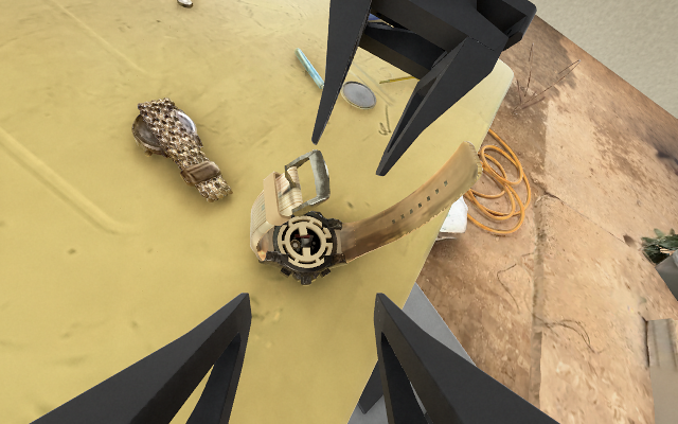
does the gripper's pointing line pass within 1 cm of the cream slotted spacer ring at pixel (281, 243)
No.
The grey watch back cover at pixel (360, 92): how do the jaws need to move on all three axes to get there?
Right: 4.1 cm; up: 7.5 cm; forward: 21.4 cm.
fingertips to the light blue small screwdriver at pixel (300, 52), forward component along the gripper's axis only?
22.1 cm.
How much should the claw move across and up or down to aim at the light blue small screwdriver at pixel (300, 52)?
Left: 1.8 cm; up: 11.0 cm.
